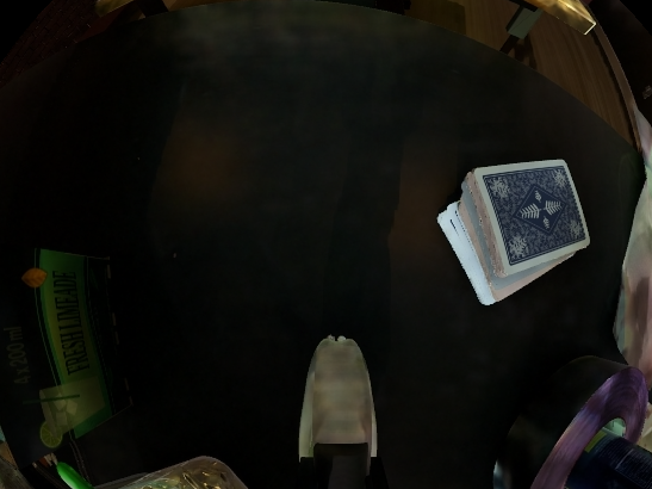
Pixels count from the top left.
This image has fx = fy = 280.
from the fingertips, is the white napkin at pixel column 639, row 322 under 41 centimeters away
Return a boolean.

true

